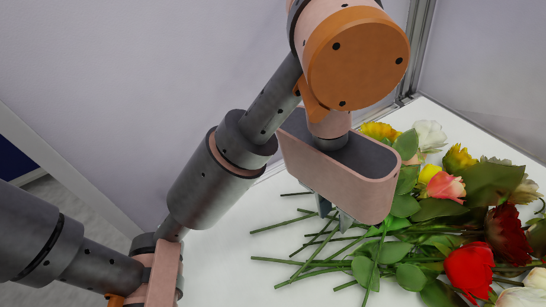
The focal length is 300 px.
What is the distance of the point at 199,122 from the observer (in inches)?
19.70

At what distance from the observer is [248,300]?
1.441 ft

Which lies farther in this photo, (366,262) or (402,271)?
(366,262)

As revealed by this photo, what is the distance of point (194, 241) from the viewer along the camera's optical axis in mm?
521

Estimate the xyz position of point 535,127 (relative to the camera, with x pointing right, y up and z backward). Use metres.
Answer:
(0.445, 0.044, -0.499)

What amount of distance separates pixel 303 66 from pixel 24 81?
367mm

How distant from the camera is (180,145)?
511 mm

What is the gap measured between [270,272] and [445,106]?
0.51 m

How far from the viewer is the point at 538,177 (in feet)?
1.57

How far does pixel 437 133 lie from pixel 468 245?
0.18 m

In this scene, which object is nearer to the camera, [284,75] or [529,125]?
[284,75]

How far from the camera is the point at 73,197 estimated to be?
1702 mm

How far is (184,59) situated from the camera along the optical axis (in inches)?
16.68

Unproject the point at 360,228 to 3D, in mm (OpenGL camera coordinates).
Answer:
(142, -121, -479)

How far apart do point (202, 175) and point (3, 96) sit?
294 mm

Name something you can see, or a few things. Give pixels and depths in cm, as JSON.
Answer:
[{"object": "red rose", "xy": [463, 261], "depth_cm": 37.3}, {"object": "white rose", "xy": [423, 134], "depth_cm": 48.7}, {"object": "pink rose", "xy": [449, 184], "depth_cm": 41.4}, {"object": "cream tulip", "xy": [545, 281], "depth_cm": 35.7}]

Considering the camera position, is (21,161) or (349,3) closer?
(349,3)

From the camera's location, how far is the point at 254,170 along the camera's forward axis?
0.26m
